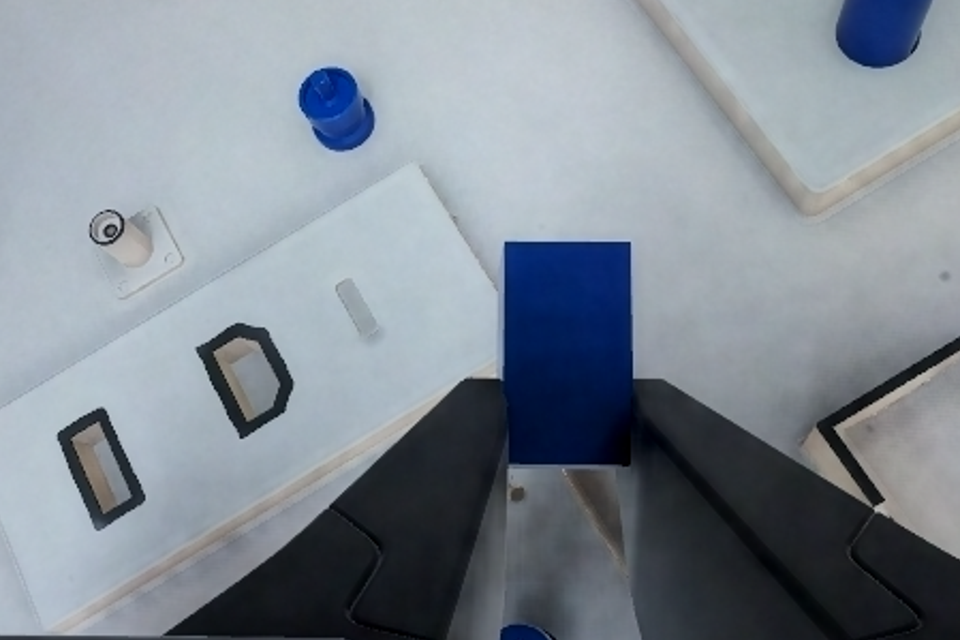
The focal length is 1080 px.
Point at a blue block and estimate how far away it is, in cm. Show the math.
Location: (571, 341)
Edge pixels: (564, 241), (564, 468)
Apparent span = 468 - 241 = 227 px
Actual span: about 2.1 cm
Distance = focal length * actual span / apparent span = 1080 * 2.1 / 227 = 10.0 cm
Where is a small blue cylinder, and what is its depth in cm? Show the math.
Location: (341, 103)
Edge pixels: (310, 123), (363, 94)
Apparent span = sqrt((363 - 310)^2 + (123 - 94)^2) = 60 px
Actual span: about 1.3 cm
Distance = focal length * actual span / apparent span = 1080 * 1.3 / 60 = 23.4 cm
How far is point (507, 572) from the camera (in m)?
0.21
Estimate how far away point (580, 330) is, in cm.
10.1
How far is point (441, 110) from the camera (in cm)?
25.3
